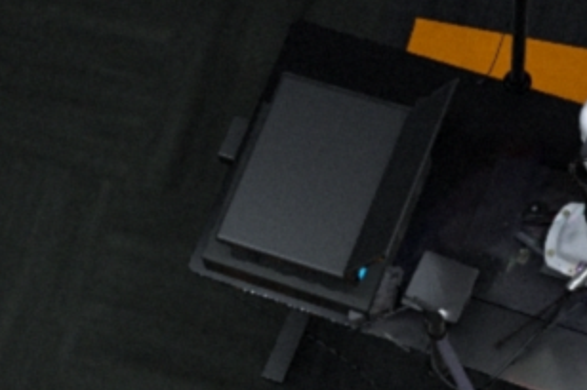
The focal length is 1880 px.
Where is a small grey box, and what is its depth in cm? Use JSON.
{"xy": [435, 271], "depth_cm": 375.7}
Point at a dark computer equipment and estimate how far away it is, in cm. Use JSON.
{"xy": [361, 160], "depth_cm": 371.9}
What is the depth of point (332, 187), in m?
3.719
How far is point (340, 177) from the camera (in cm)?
372.0
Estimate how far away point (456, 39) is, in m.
4.747
